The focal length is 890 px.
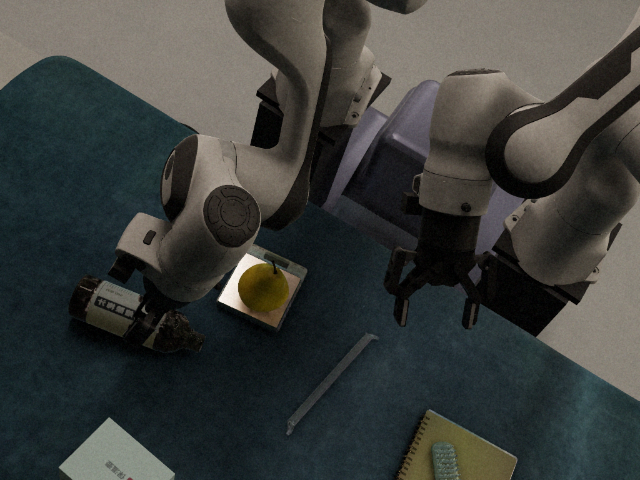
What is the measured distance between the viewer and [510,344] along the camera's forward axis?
1432 millimetres

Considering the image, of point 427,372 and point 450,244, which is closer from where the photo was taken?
point 450,244

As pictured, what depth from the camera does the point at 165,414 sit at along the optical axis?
125.3cm

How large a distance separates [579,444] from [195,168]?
74.3 centimetres

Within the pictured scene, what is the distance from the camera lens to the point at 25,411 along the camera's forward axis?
1.215m

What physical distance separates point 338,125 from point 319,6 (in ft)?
1.981

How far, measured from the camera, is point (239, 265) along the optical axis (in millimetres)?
1386

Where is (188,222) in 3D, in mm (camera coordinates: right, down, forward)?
(-150, -20, 1013)

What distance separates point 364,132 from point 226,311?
2.770 feet

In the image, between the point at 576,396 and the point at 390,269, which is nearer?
the point at 390,269

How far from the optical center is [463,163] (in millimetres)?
1085

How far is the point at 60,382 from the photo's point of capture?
4.090 feet

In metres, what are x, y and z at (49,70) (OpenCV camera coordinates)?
(-0.467, -0.292, 1.535)

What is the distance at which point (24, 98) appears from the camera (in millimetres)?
1494

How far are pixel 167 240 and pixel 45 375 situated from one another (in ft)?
1.056

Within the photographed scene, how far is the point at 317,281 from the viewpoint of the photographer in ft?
4.658

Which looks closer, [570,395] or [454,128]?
[454,128]
